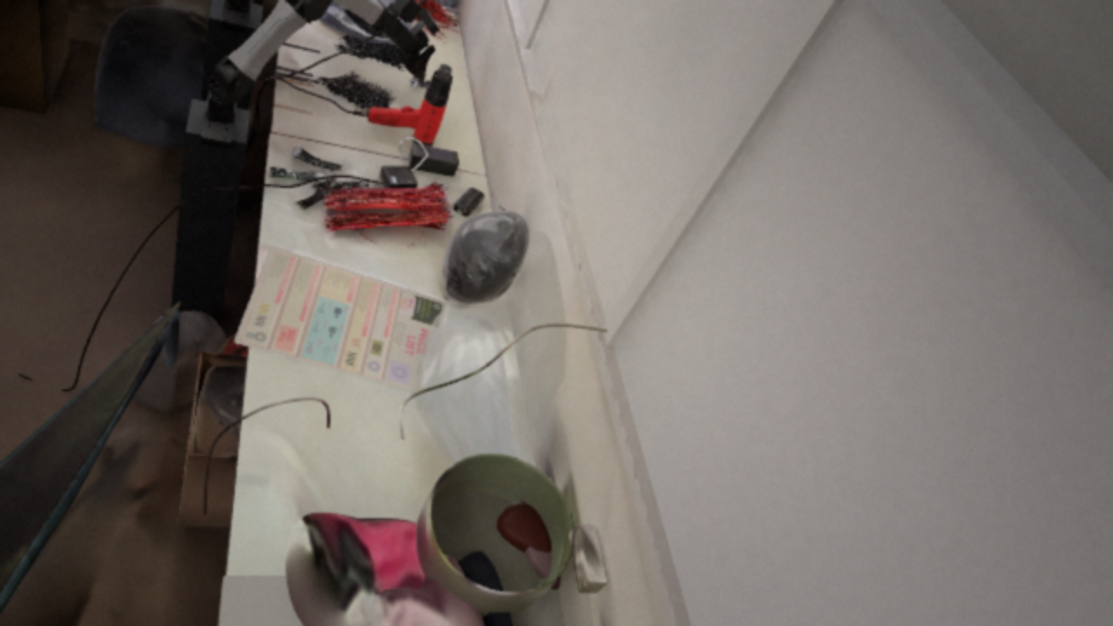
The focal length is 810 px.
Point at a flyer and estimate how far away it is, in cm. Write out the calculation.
Position in the image: (371, 326)
Opposite edges: (252, 293), (420, 347)
Apparent size = sqrt((420 - 252)**2 + (347 - 293)**2) = 176 px
Real size ~ 37.2 cm
Distance from the camera = focal length * real size / apparent size = 810 * 37.2 / 176 = 171.2 cm
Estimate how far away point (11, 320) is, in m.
2.299
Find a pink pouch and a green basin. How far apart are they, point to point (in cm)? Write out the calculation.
Pink pouch: at (379, 555), depth ~ 141.9 cm
Green basin: at (468, 505), depth ~ 157.9 cm
Offset across the image ~ 14.7 cm
Depth offset = 157.9 - 141.9 = 16.0 cm
Straight-line distance = sqrt(offset across the image**2 + depth offset**2) = sqrt(14.7**2 + 16.0**2) = 21.7 cm
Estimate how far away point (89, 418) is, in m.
1.754
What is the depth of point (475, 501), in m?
1.590
